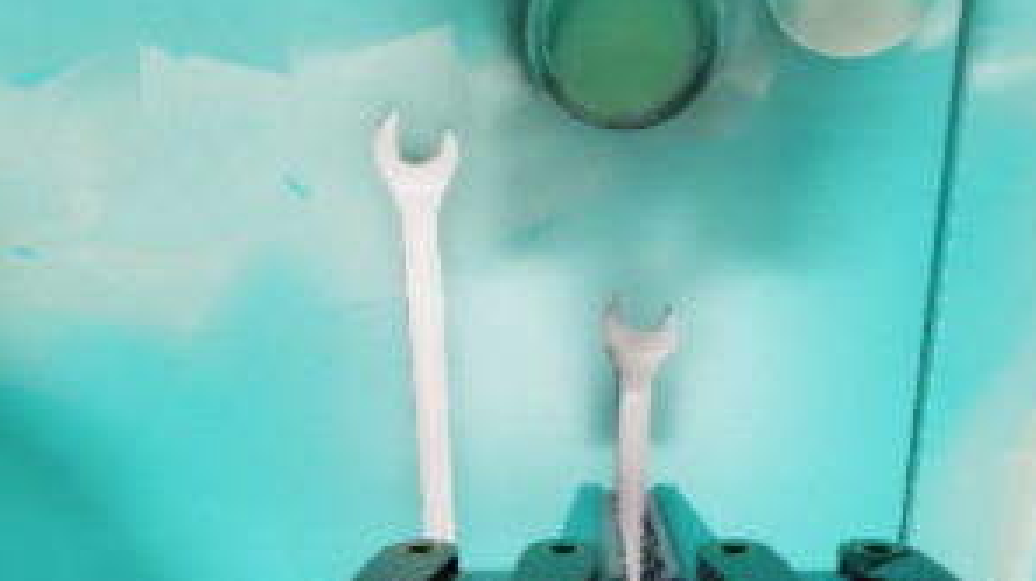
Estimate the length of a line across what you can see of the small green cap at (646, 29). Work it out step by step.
True size ~ 3.7 cm
Edges: (528, 29), (723, 29)
Size in pixels = 723 - 528 = 195 px
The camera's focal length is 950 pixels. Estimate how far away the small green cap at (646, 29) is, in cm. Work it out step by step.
Depth = focal length * true size / size in pixels = 950 * 3.7 / 195 = 18.0 cm
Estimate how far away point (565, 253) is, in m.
0.213
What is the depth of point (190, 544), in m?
0.243
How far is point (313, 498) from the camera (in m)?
0.238
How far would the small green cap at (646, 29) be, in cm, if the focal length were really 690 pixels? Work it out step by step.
Depth = focal length * true size / size in pixels = 690 * 3.7 / 195 = 13.1 cm
